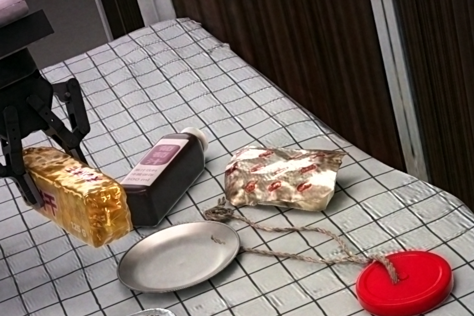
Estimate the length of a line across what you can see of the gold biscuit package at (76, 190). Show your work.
Physical size ≈ 6.9 cm
Edges: (56, 223), (91, 167)
Size in pixels = √((91 - 56)² + (223 - 167)²) = 66 px
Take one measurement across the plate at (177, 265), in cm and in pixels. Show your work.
Physical size ≈ 13.4 cm
Edges: (117, 277), (239, 236)
Size in pixels = √((239 - 117)² + (277 - 236)²) = 129 px
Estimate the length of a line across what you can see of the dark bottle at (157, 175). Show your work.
Physical size ≈ 6.3 cm
Edges: (140, 159), (181, 196)
Size in pixels = √((181 - 140)² + (196 - 159)²) = 55 px
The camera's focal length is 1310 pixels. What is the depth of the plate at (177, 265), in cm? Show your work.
Distance from the camera = focal length × physical size / size in pixels = 1310 × 13.4 / 129 = 136.1 cm
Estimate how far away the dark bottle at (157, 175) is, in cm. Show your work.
Distance from the camera = focal length × physical size / size in pixels = 1310 × 6.3 / 55 = 150.1 cm
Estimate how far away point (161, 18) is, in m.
2.03
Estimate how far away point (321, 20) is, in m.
1.76
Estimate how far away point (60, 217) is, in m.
1.30
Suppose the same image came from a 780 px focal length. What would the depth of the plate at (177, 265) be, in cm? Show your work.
Distance from the camera = focal length × physical size / size in pixels = 780 × 13.4 / 129 = 81.0 cm
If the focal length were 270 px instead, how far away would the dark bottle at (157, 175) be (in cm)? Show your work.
Distance from the camera = focal length × physical size / size in pixels = 270 × 6.3 / 55 = 30.9 cm
